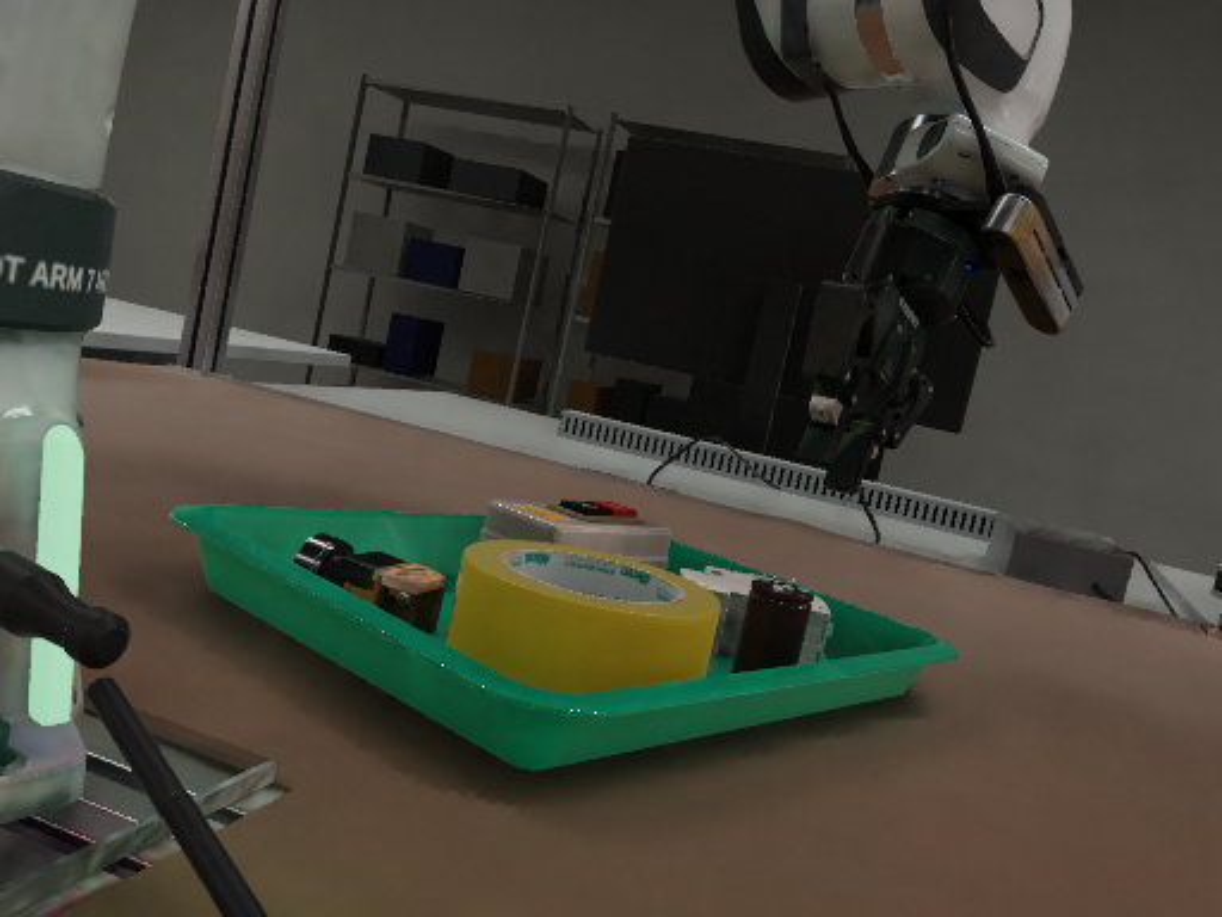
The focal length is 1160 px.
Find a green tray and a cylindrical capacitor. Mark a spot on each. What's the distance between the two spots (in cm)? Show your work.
Green tray: pixel (538, 736), depth ≈ 39.3 cm
Cylindrical capacitor: pixel (762, 641), depth ≈ 54.1 cm
Gap in the image plane ≈ 9.6 cm
Depth gap = 54.1 − 39.3 = 14.8 cm
Total distance = √(gap in the image plane² + depth gap²) = √(9.6² + 14.8²) = 17.6 cm
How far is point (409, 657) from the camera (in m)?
0.426
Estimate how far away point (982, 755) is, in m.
0.537
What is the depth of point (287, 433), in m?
1.088
